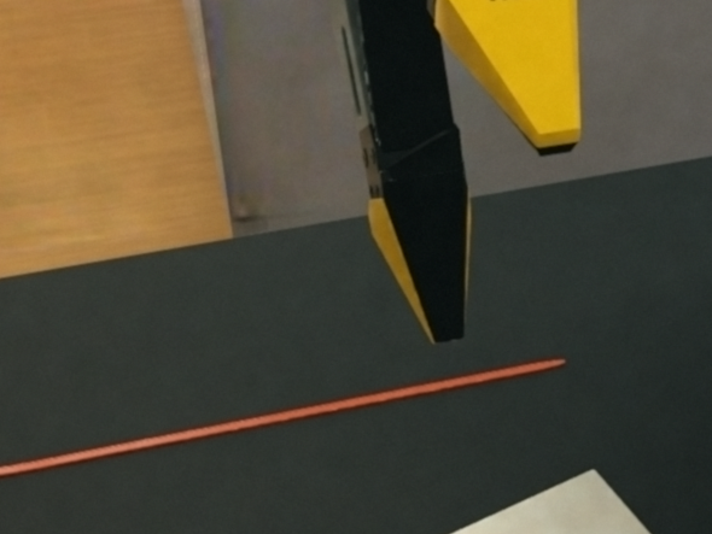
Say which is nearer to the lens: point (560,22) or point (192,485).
point (560,22)
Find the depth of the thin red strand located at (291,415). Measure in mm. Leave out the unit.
689
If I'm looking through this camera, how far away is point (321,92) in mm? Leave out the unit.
1892
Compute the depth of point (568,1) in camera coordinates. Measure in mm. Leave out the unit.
267
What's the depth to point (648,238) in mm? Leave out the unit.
791
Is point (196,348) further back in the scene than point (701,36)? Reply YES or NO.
NO
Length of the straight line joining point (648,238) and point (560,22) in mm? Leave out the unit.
546
